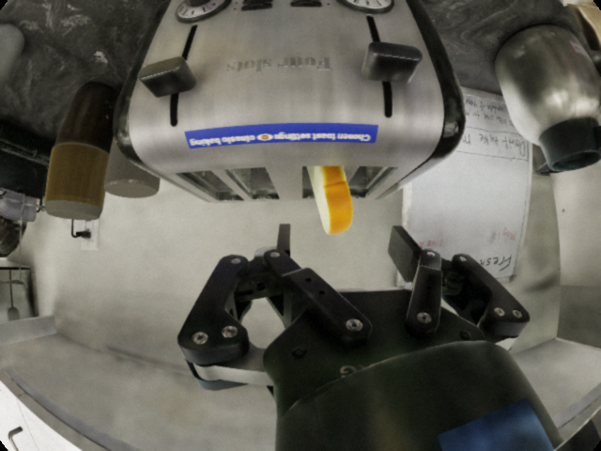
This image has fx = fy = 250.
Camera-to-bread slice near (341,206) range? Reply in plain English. The bread slice near (341,206) lies at roughly 21.4 centimeters from the camera.
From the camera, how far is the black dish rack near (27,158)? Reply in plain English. The z-distance from the camera to the black dish rack near (27,158) is 31.1 centimeters.
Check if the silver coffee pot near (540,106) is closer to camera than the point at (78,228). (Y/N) Y
